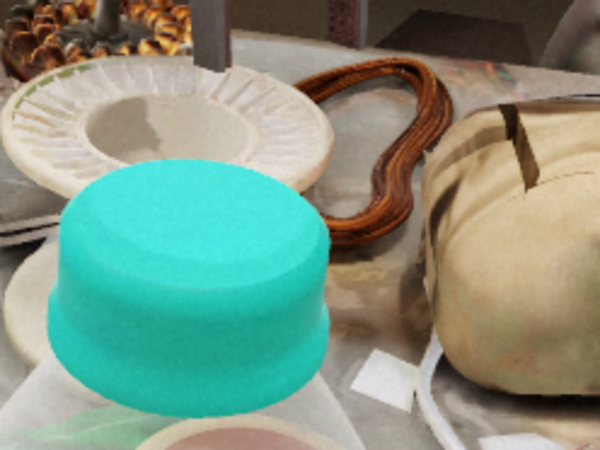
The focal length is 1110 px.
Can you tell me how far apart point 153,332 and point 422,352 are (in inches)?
15.12

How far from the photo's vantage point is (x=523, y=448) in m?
0.451

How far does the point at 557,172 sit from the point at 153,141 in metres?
0.173

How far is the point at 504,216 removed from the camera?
0.433 meters

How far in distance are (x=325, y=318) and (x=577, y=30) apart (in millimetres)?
1713

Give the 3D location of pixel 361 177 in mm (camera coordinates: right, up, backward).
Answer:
(34, 27, -634)

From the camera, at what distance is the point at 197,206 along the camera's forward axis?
142mm

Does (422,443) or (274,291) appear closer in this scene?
(274,291)

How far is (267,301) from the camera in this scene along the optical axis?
0.127 metres

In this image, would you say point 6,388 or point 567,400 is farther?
point 567,400

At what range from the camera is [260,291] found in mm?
127

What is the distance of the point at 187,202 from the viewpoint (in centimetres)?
14.2

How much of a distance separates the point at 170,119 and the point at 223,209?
0.353 m

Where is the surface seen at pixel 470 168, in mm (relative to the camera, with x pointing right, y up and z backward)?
(68, 23, -457)

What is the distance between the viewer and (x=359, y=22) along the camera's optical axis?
0.472 m

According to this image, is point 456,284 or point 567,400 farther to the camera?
point 567,400

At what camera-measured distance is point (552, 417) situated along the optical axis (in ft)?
1.556
